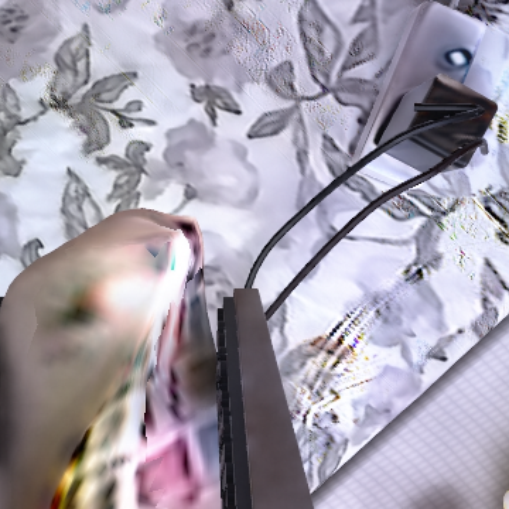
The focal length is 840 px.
Input: How far must the jaws travel forward to reach the level of the black charging cables at pixel [465, 113]? Answer in a sentence.
Output: The approach-axis offset between the TCP and the black charging cables at pixel [465, 113] is 297 mm.
